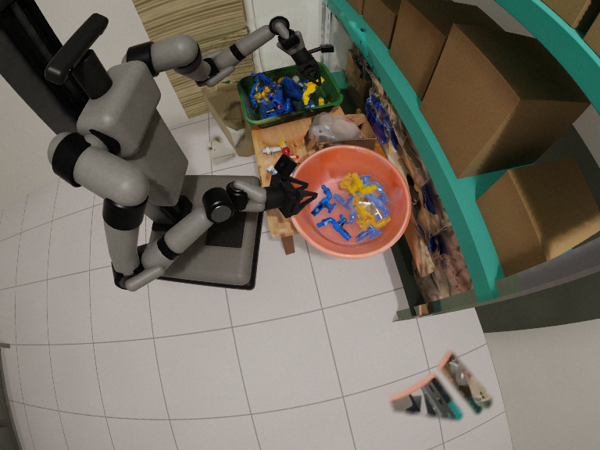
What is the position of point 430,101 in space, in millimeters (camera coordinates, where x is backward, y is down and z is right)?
(-589, -296, 313)

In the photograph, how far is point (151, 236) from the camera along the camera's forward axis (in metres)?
1.113

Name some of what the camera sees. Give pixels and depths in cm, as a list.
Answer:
- blue tap [339, 224]: 87.8 cm
- bagged tap [361, 216]: 84.3 cm

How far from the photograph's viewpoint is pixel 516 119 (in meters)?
0.379

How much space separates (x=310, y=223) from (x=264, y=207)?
0.250 m

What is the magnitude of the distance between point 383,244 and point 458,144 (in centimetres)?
34.9

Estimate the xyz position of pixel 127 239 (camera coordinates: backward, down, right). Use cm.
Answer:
(-49.5, 2.9, -34.2)

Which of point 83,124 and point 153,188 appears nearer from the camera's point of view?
point 83,124

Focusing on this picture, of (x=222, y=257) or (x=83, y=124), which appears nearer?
(x=83, y=124)

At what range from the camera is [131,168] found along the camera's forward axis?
0.434 m

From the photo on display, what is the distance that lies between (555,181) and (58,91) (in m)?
1.031

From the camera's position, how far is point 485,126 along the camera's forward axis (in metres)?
0.434

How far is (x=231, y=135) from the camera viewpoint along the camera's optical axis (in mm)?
1310

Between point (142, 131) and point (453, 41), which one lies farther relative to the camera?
point (142, 131)

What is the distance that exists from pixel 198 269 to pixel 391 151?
2.737 feet

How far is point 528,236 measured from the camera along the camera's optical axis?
15.98 inches

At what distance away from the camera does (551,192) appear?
41.1 centimetres

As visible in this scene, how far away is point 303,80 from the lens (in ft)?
3.726
